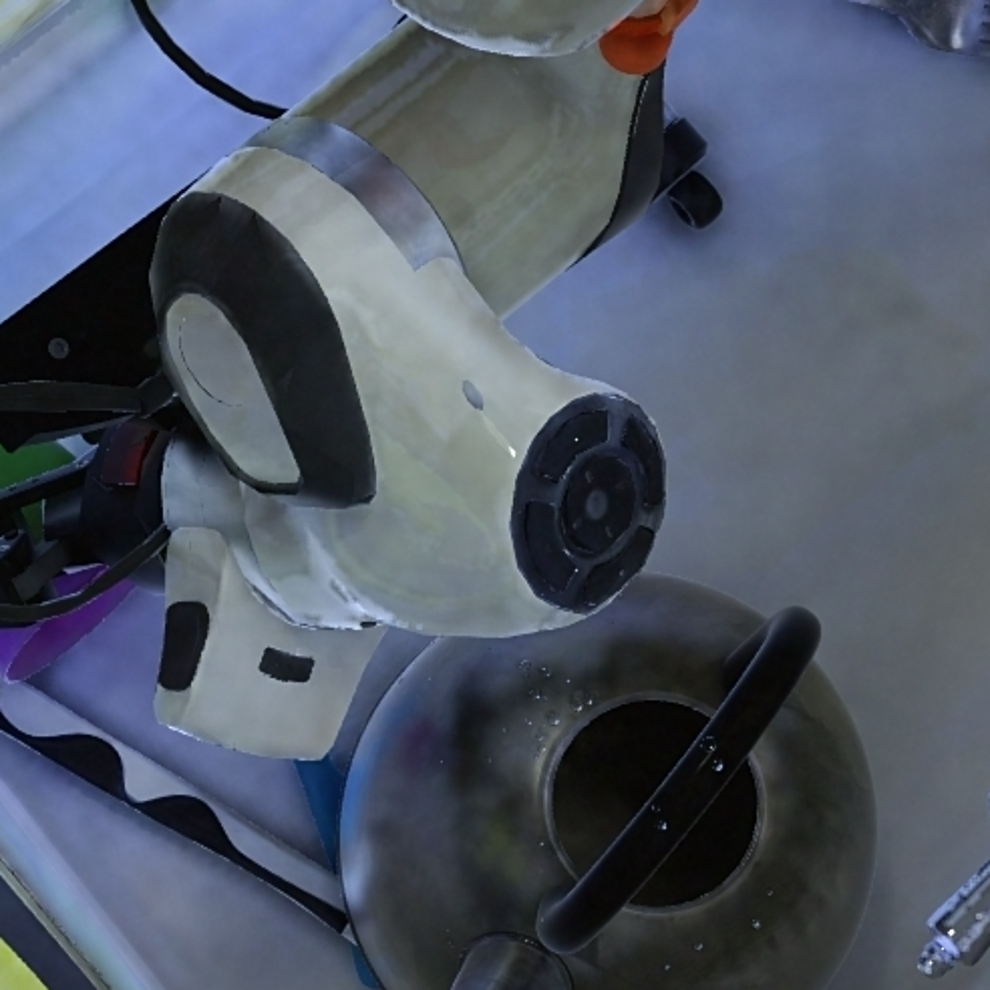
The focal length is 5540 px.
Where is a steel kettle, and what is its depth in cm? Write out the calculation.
Position in the image: (648, 936)
Edge pixels: (352, 932), (869, 765)
Size in pixels = sqrt((869 - 352)^2 + (932 - 765)^2) = 543 px
Real size: about 19.6 cm
Depth = focal length * real size / size in pixels = 5540 * 19.6 / 543 = 200.0 cm
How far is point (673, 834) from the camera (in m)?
1.815
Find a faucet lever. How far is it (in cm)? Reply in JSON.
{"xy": [972, 936], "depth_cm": 167.8}
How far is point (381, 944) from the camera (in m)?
1.981
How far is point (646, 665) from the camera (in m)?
1.925
